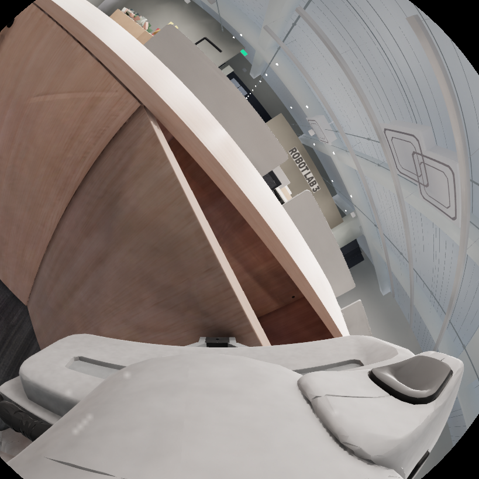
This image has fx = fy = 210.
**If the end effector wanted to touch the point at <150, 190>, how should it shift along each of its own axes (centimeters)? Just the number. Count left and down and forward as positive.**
(+7.0, -14.3, +2.1)

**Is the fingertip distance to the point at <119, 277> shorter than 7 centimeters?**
no

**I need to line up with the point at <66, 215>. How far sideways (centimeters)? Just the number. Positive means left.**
+27.1

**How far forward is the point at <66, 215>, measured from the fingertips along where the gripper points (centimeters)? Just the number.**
12.0

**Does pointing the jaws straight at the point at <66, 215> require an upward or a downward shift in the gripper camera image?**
up

